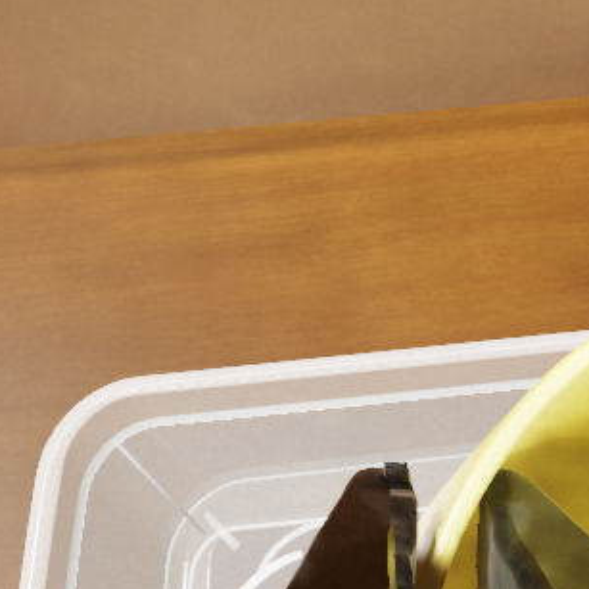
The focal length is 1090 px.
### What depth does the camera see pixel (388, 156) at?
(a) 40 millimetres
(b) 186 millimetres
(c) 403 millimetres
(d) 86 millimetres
c

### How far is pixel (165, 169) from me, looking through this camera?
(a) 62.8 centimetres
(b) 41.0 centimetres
b

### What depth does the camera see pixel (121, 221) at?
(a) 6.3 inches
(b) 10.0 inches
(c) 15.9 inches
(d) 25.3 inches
c

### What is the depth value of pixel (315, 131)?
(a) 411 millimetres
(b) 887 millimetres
a

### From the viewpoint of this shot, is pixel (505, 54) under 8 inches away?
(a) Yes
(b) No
b

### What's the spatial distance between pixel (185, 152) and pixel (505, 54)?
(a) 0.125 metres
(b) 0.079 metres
a

